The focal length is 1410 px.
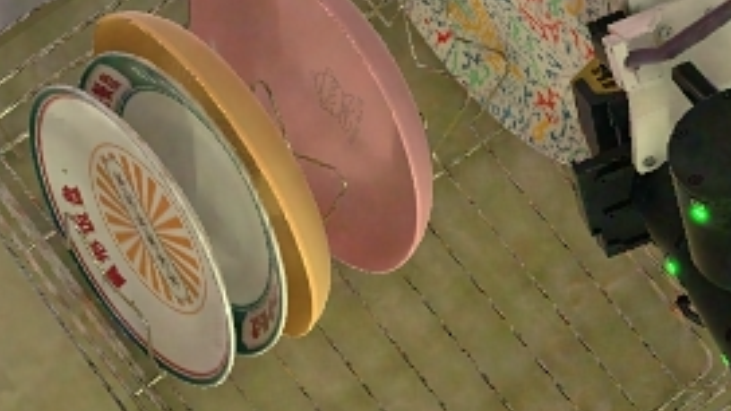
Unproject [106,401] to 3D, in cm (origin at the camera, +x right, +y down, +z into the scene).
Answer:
(-15.4, 11.7, 83.4)

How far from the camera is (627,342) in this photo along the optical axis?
0.857 metres

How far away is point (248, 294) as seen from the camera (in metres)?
0.775

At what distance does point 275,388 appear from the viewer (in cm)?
84.1

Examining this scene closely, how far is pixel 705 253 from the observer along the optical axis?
51.4 cm

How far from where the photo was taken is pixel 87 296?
0.822 metres

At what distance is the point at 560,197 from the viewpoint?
2.893 ft

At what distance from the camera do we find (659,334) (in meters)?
0.859

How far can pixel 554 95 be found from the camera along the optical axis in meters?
0.787

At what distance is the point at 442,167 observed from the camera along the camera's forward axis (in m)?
0.851
